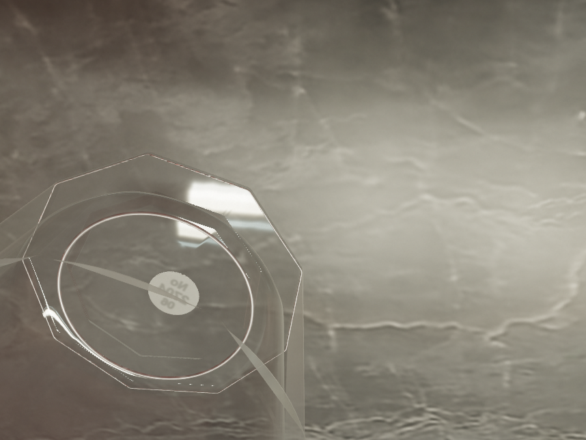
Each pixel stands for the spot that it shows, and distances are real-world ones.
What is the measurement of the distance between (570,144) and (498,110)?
0.018m

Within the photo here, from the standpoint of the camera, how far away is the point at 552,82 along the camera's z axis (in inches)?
5.70

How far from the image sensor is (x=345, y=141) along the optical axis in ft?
0.517

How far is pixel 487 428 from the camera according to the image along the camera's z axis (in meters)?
0.191

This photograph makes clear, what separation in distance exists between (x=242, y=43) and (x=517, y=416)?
124 millimetres

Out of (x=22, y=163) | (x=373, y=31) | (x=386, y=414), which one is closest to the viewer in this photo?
(x=373, y=31)

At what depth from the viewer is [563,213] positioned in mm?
158

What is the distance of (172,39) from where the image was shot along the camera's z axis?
15.2 centimetres

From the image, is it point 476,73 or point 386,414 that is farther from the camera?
point 386,414

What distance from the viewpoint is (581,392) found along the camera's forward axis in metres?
0.181

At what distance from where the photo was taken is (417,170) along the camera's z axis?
0.520ft

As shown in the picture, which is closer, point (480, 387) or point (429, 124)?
point (429, 124)

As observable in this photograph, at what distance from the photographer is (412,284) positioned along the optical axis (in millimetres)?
173

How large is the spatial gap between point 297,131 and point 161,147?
0.034 m

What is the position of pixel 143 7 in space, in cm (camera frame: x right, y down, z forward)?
(-3.3, -4.7, 15.0)

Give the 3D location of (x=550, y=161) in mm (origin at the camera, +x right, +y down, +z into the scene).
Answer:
(58, -13, 153)

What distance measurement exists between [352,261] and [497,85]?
0.056 m

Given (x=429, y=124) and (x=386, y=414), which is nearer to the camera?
(x=429, y=124)

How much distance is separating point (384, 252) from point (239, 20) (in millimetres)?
66

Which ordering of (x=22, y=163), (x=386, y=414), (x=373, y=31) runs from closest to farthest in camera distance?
(x=373, y=31)
(x=22, y=163)
(x=386, y=414)

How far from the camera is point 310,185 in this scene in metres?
0.164

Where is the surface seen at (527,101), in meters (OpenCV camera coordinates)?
(0.051, -0.026, 0.147)
